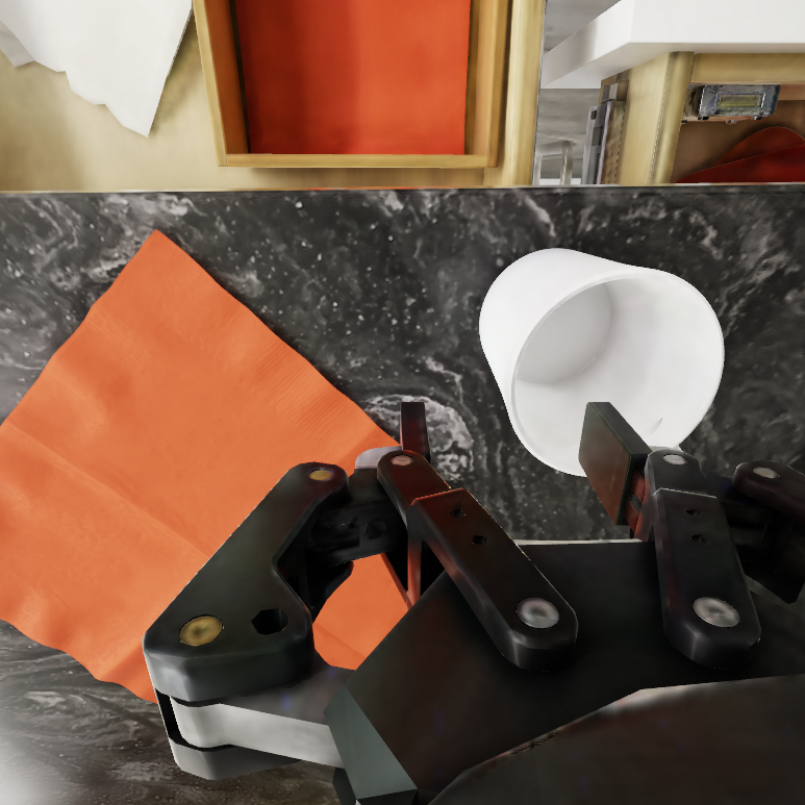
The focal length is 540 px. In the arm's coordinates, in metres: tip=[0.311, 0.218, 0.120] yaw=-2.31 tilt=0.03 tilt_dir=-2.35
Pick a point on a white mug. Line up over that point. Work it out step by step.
White mug: pixel (556, 316)
Where the gripper would land: (462, 345)
Gap right in the image ≈ 0.041 m
Gap up in the image ≈ 0.016 m
Image right, in the arm's axes = (cos(yaw), sin(yaw)) = (cos(-2.31), sin(-2.31)) = (-0.674, -0.739)
Image up, in the arm's axes = (-sin(yaw), cos(yaw)) = (0.739, -0.674)
Move = gap right * image right + gap up * image up = 0.041 * (-0.674, -0.739) + 0.016 * (0.739, -0.674) = (-0.016, -0.041) m
Goal = tip + move = (0.311, 0.218) + (-0.016, -0.041) = (0.295, 0.177) m
Distance to move = sqrt((-0.016)^2 + (-0.041)^2) = 0.044 m
Lined up already (within 0.02 m)? 0.044 >= 0.02, so no
